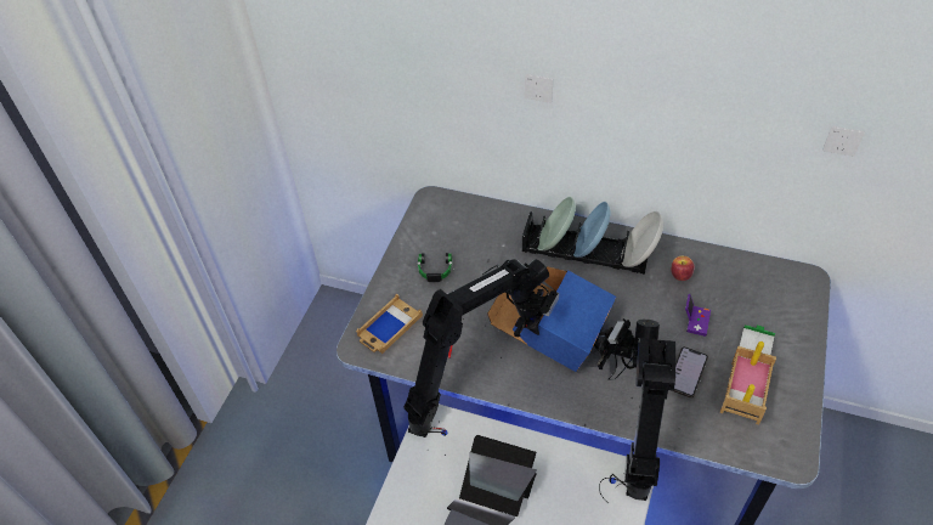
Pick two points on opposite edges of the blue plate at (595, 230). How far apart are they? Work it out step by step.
Actual size ≈ 19.4 cm
Edges: (576, 257), (608, 204)
Apparent size = √((608 - 576)² + (257 - 204)²) = 62 px
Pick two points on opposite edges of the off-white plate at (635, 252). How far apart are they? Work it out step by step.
Actual size ≈ 19.6 cm
Edges: (626, 267), (659, 212)
Apparent size = √((659 - 626)² + (267 - 212)²) = 64 px
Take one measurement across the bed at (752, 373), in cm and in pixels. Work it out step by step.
Actual size ≈ 10.8 cm
Edges: (731, 368), (770, 377)
Apparent size = √((770 - 731)² + (377 - 368)²) = 40 px
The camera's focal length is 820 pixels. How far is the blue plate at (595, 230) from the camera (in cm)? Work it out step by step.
Distance from the camera = focal length · actual size / apparent size = 820 · 19.4 / 62 = 256.6 cm
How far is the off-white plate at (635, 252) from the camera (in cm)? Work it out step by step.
Distance from the camera = focal length · actual size / apparent size = 820 · 19.6 / 64 = 251.1 cm
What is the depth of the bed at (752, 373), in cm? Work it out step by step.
Distance from the camera = focal length · actual size / apparent size = 820 · 10.8 / 40 = 221.4 cm
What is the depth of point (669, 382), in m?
1.90
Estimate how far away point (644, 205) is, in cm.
263.3
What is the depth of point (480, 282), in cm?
205.7
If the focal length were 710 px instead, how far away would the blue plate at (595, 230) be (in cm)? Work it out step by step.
Distance from the camera = focal length · actual size / apparent size = 710 · 19.4 / 62 = 222.2 cm
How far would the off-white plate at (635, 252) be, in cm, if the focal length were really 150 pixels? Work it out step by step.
Distance from the camera = focal length · actual size / apparent size = 150 · 19.6 / 64 = 45.9 cm
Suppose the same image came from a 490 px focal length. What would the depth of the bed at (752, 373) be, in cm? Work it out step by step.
Distance from the camera = focal length · actual size / apparent size = 490 · 10.8 / 40 = 132.3 cm
